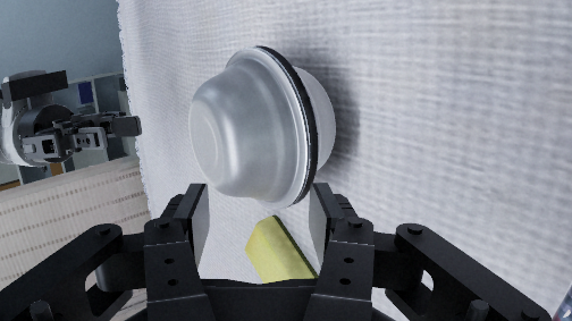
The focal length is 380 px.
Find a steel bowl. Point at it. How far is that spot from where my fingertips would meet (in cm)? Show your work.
Where the fingertips would meet: at (258, 209), depth ≈ 15.6 cm
Steel bowl: at (229, 135), depth ≈ 24.9 cm
Ahead = object depth − fingertip depth = 24.9 − 15.6 = 9.3 cm
Right of the fingertips ≈ -1.9 cm
Down from the fingertips ≈ -3.7 cm
Total distance = √(ahead² + right² + down²) = √(9.3² + (-1.9)² + (-3.7)²) = 10.2 cm
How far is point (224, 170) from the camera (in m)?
0.264
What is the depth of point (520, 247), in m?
0.179
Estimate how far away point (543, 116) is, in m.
0.154
